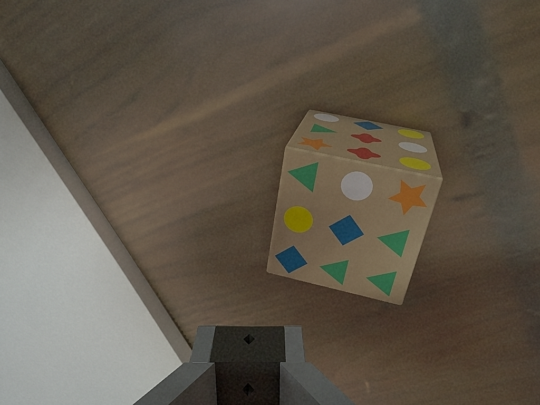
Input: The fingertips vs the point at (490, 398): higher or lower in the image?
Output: higher
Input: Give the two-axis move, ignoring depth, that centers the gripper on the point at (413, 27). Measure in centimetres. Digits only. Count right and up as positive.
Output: [+6.3, +8.5]
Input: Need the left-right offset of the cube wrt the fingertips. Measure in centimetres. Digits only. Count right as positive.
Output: +4.5
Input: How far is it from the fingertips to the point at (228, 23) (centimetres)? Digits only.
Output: 13.6
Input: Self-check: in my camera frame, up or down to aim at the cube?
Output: up
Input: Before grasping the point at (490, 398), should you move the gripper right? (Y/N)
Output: Y
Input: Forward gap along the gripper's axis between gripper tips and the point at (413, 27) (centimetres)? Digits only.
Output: 8.6
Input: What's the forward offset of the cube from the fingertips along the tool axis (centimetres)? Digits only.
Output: 3.9
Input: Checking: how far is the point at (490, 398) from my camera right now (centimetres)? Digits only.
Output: 25.2
